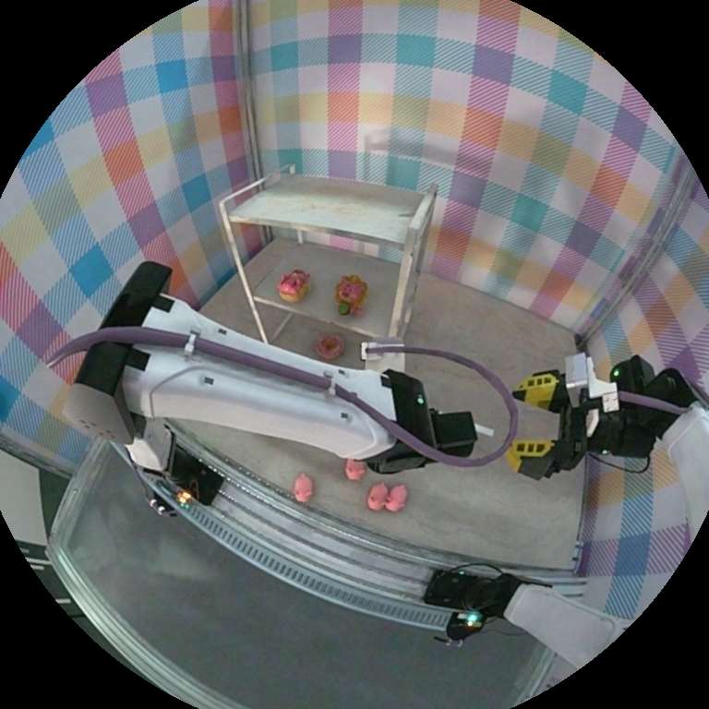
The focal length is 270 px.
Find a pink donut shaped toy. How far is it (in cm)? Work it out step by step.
Position in the image: (325, 348)
Edges: (315, 346), (343, 346)
Span in pixels = 343 - 315 = 28 px
Physical span: about 6.1 cm
Distance = focal length * physical span / span in pixels = 270 * 6.1 / 28 = 58.8 cm
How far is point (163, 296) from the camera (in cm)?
12.5
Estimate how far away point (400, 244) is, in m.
0.29
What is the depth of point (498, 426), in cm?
50.4
